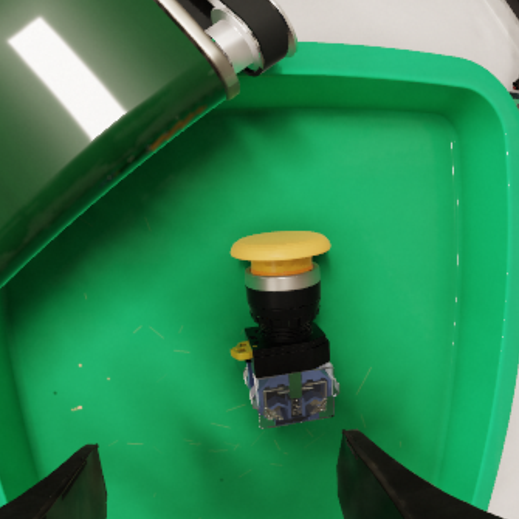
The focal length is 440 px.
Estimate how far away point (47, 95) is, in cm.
10.5
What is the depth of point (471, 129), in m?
0.166
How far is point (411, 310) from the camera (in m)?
0.194
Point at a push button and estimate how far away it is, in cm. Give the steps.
Position in the image: (295, 355)
Endpoints: (276, 232), (288, 424)
Size in the image = √((288 − 276)² + (424 − 232)²) = 192 px
Physical size ≈ 7.5 cm
Distance = focal length × physical size ÷ size in the image = 440 × 7.5 ÷ 192 = 17.2 cm
